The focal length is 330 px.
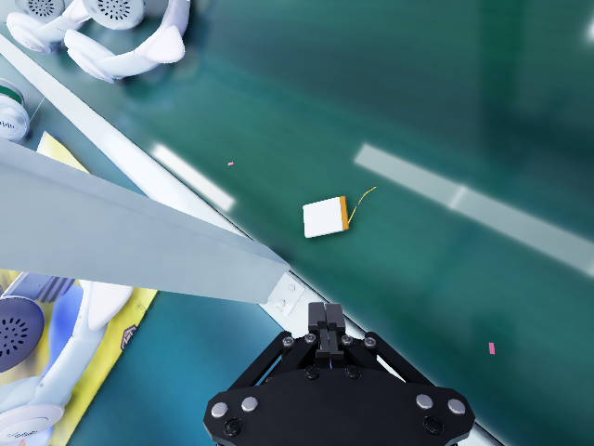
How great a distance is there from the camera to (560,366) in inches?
7.77

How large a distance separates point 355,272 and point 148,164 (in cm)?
32.6

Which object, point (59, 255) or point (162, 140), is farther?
point (162, 140)

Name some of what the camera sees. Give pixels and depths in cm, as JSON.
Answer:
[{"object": "white battery pack", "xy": [314, 214], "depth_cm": 30.1}, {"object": "white headphones", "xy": [32, 397], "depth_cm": 33.4}]

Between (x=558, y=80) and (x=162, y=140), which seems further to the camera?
(x=162, y=140)

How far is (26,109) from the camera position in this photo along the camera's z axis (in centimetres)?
72.0

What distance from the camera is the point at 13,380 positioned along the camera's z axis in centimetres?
45.8

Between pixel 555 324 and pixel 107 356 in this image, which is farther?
pixel 107 356

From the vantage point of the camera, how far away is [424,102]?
0.284 m

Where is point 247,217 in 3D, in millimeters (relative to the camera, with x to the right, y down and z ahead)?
(-52, -5, 344)

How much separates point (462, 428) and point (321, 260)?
0.191m

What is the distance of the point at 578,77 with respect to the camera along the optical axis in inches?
9.20

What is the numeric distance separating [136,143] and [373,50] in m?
0.351

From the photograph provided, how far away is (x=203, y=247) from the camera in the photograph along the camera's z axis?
0.209m

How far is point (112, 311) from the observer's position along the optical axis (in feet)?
1.176

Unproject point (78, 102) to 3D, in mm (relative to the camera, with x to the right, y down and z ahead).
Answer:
(-399, -219, 601)

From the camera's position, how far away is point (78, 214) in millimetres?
145

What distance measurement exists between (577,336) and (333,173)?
0.208 meters
